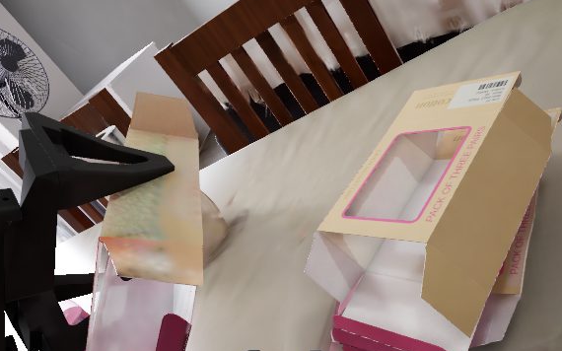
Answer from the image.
From the surface at [112, 299] to the open box located at [149, 219] it is 9.9 cm.
From where the picture was taken, the open box located at [149, 219] is about 22.3 cm away.
The depth of the surface at [259, 10] is 85.6 cm.
The depth of the surface at [458, 287] is 25.1 cm.
As the crow flies, the surface at [259, 10] to the surface at [414, 55] is 80.5 cm.
The camera's distance to the surface at [112, 299] comes out to 29.1 cm.
Between the surface at [176, 144] and the surface at [458, 287], the distance is 19.3 cm.
